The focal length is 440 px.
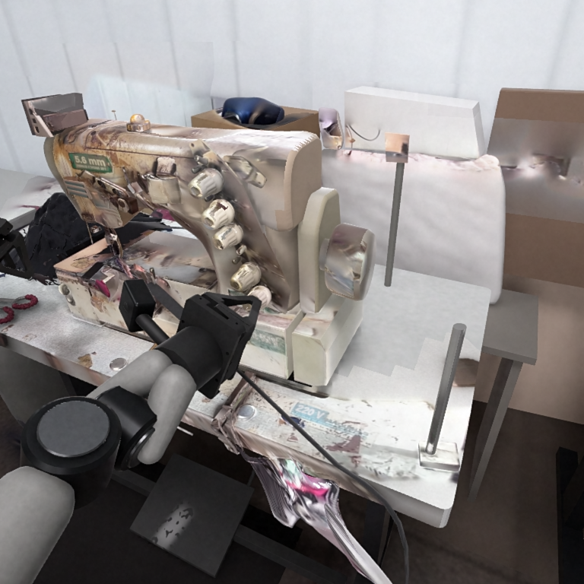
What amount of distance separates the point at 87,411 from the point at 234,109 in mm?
864

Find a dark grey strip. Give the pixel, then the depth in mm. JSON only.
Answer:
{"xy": [283, 412], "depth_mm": 521}

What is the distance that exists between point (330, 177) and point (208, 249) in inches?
23.04

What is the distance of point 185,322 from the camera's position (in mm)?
439

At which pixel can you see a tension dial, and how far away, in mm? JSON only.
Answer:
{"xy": [221, 217], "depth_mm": 489}

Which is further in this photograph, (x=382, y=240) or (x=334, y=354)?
(x=382, y=240)

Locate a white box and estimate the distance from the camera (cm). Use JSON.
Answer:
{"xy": [447, 121], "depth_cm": 94.6}

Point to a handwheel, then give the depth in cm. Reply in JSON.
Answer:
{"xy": [338, 257], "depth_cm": 51.7}

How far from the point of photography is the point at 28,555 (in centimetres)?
25.1

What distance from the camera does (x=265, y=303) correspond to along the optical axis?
540 mm

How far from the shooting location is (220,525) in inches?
45.36

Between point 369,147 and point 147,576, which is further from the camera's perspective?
point 147,576

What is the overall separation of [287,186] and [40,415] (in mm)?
331

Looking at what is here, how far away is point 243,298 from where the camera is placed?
498mm

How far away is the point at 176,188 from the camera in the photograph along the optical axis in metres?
0.55

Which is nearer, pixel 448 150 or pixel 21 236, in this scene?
pixel 21 236

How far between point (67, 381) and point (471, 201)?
1.18m

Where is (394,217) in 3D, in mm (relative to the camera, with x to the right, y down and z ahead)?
(186, -135, 793)

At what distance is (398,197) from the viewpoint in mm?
771

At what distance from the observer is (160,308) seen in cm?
70.8

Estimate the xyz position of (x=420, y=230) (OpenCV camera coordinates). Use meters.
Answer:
(0.312, -0.149, 1.060)
